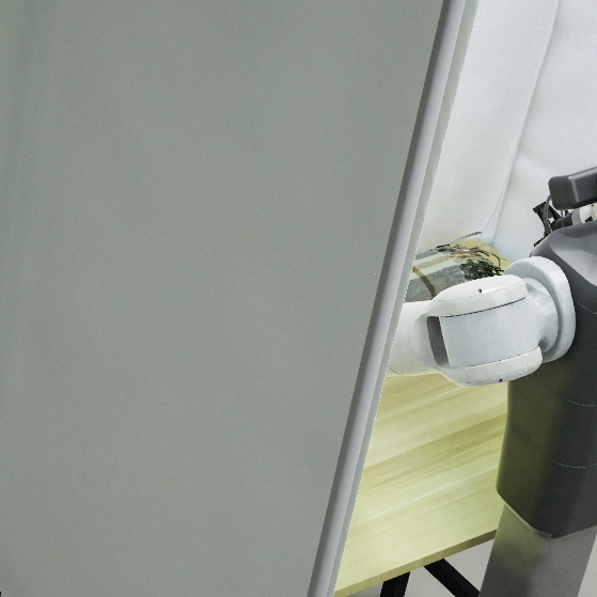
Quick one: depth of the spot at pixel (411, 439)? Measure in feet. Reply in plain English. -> It's roughly 11.5 feet from the lens.
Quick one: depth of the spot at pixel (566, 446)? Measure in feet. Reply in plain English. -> It's roughly 10.1 feet from the lens.
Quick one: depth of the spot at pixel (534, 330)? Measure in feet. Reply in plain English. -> It's roughly 9.7 feet from the lens.
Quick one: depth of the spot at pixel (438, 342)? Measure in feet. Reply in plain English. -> It's roughly 9.9 feet from the lens.
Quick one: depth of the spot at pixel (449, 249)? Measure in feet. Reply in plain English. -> It's roughly 12.6 feet from the lens.
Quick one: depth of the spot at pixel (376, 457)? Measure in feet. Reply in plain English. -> It's roughly 11.3 feet from the lens.
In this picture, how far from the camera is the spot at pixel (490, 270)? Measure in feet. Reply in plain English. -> That's 12.5 feet.
